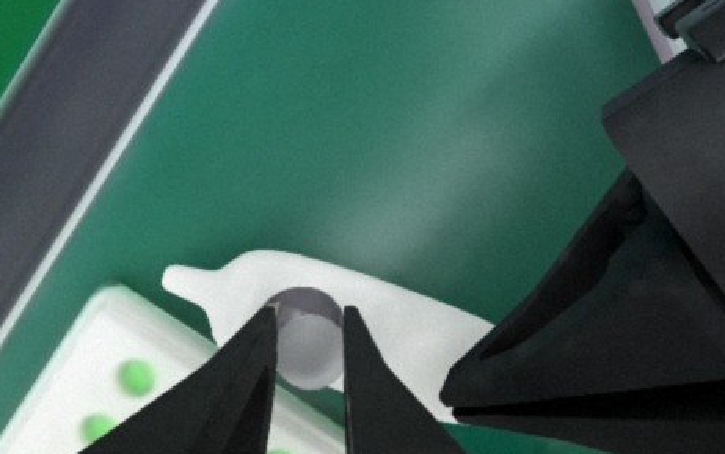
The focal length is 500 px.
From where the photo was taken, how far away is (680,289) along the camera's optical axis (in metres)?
0.073

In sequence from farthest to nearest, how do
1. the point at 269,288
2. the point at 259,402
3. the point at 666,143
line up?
the point at 269,288 > the point at 259,402 > the point at 666,143

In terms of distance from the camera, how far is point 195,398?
0.263 feet

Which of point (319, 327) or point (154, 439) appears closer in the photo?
point (154, 439)

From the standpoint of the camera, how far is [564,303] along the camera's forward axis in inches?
5.06

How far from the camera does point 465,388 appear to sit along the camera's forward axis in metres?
0.123

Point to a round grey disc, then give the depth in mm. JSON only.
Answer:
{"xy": [319, 362], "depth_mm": 130}

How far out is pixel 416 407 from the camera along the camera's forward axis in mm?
78

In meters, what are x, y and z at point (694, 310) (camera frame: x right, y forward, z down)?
(0.048, 0.073, 0.012)

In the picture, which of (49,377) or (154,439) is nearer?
(154,439)

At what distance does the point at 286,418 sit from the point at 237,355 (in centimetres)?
7.2

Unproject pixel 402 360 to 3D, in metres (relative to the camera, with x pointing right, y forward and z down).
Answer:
(0.012, 0.145, 0.039)

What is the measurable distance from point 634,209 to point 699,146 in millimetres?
57

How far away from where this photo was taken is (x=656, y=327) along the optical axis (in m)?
0.078

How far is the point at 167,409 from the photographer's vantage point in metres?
0.077

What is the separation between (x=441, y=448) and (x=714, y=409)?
0.165ft

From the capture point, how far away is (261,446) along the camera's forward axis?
0.361 ft
